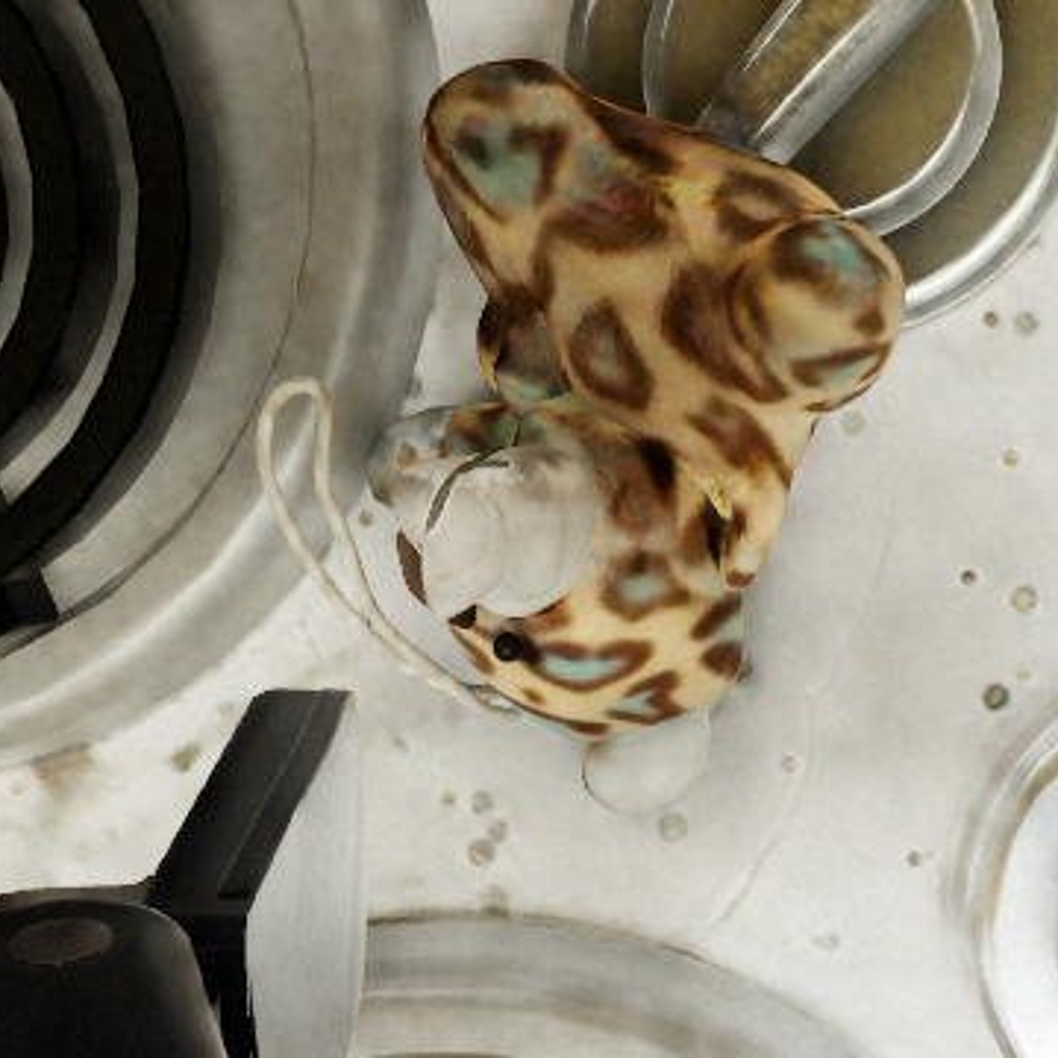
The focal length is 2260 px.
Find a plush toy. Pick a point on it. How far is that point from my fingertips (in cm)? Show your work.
Where the fingertips would meet: at (735, 831), depth: about 14.9 cm
Plush toy: at (745, 318), depth: about 19.3 cm
Forward = object depth - fingertip depth = 19.3 - 14.9 = 4.4 cm
Right of the fingertips: about 0.2 cm
Down from the fingertips: about -3.8 cm
Straight-line distance = sqrt(forward^2 + right^2 + down^2) = sqrt(4.4^2 + 0.2^2 + (-3.8)^2) = 5.8 cm
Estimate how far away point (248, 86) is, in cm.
23.8
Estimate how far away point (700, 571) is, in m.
0.210
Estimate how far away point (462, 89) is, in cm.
20.7
